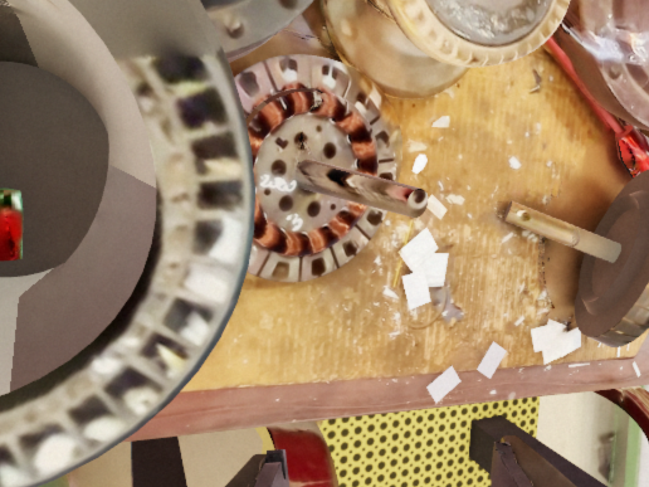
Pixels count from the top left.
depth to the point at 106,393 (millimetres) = 160
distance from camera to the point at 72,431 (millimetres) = 158
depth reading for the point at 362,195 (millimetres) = 272
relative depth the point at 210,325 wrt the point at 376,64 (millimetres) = -182
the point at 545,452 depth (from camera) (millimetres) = 723
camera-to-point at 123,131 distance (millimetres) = 190
